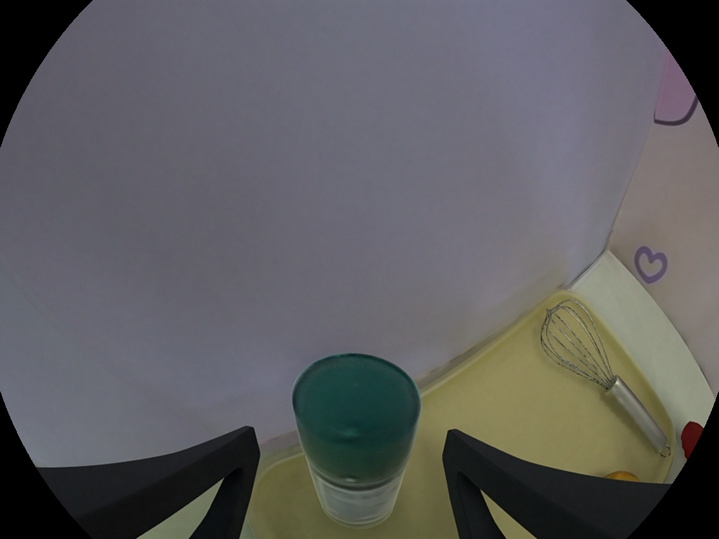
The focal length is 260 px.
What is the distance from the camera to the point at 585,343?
155 mm

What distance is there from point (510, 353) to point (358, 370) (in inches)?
5.55

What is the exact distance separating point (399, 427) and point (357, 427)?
0.011 metres

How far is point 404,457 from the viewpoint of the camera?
0.208 ft

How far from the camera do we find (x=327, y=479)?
6.6 centimetres

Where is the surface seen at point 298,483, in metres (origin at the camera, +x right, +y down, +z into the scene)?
(-0.033, 0.118, 0.107)

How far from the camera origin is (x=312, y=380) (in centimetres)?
6.9

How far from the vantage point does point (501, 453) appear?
45mm

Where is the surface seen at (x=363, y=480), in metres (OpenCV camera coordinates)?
(0.001, 0.063, 0.060)

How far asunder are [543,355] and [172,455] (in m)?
0.214

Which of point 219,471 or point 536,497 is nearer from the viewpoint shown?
point 536,497

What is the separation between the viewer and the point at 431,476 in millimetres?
109

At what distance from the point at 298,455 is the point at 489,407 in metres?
0.117

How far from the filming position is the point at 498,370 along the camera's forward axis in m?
0.150

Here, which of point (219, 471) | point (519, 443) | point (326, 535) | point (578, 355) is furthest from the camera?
point (578, 355)

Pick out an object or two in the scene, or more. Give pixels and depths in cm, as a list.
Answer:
- metal whisk [623, 403]: 10.1 cm

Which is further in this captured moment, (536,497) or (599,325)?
(599,325)

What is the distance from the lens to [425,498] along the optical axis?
0.329 feet
